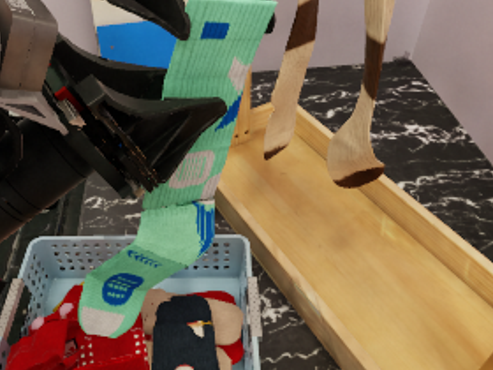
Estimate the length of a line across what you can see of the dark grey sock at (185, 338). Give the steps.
Real size ≈ 7.1 cm
Edge pixels: (153, 341), (214, 337)
Size in pixels = √((214 − 153)² + (341 − 337)²) = 61 px
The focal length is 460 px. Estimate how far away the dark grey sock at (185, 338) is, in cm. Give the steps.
Distance = focal length × real size / size in pixels = 460 × 7.1 / 61 = 53.5 cm
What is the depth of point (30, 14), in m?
0.219
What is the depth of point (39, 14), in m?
0.224
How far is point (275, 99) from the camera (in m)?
0.564
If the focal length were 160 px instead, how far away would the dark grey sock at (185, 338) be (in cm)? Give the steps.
Distance = focal length × real size / size in pixels = 160 × 7.1 / 61 = 18.6 cm
